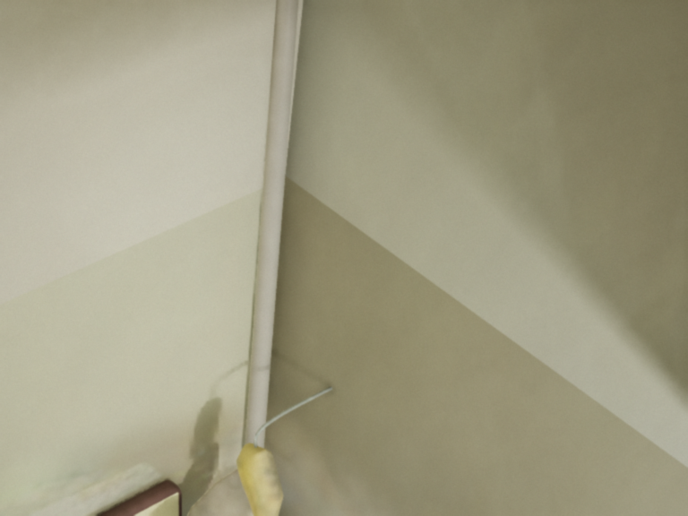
**Question:** What's farther from the viewpoint: point <537, 399> or point <681, 122>?
**Answer:** point <537, 399>

**Question:** Find the real distance, not the image one, between point <681, 122> and the yellow cylinder @ <264, 470>. (Unit: meters) Roughly is fine. Digits only.
**Answer:** 0.7

**Question:** how far apart point <532, 286> and point <370, 35>
(Unit: meters) Roughly is fine. Digits only.
**Answer:** 0.3

